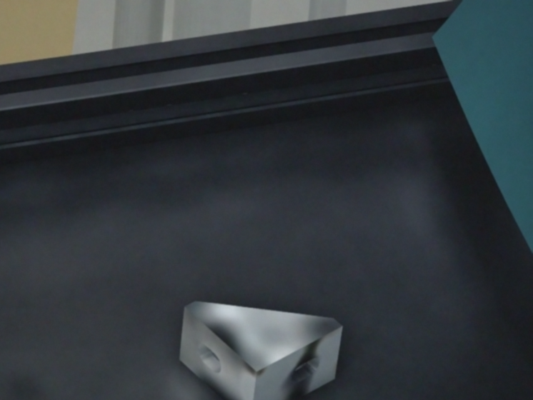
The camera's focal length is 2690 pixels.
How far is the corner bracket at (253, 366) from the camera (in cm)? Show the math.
Physical size ≈ 4.0 cm
Opposite edges: (179, 357), (335, 376)
Size in pixels = √((335 − 179)² + (376 − 357)²) = 157 px
Depth = focal length × physical size / size in pixels = 2690 × 4.0 / 157 = 68.5 cm
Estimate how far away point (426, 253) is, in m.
0.720
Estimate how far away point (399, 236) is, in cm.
72.5
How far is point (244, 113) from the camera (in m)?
0.750
